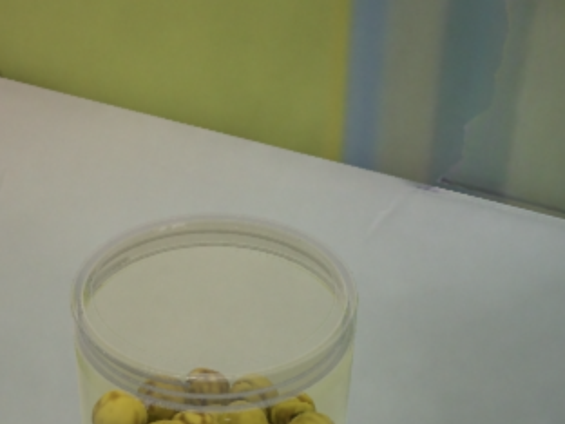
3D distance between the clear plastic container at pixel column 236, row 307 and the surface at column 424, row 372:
19 cm
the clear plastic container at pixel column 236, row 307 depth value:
32 cm
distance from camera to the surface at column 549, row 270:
57 cm
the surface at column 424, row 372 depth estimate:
48 cm
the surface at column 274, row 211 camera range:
61 cm
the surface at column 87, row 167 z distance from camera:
65 cm
